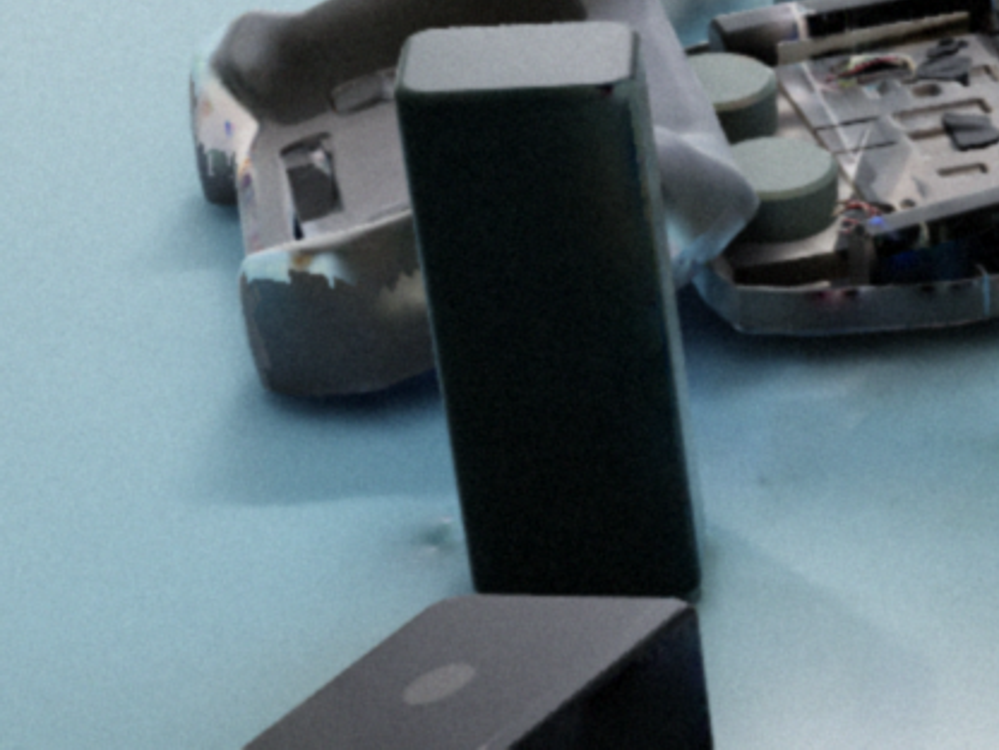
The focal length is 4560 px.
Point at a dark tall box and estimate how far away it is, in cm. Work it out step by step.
Position in the image: (579, 520)
Edge pixels: (430, 330), (674, 297)
Span in pixels = √((674 - 430)² + (330 - 297)²) = 246 px
Actual span ≈ 5.1 cm
Distance from the camera = focal length × actual span / span in pixels = 4560 × 5.1 / 246 = 94.5 cm
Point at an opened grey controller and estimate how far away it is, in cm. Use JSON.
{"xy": [916, 150], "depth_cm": 110.2}
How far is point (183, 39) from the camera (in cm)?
125.7
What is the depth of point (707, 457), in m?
1.018
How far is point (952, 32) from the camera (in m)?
1.156
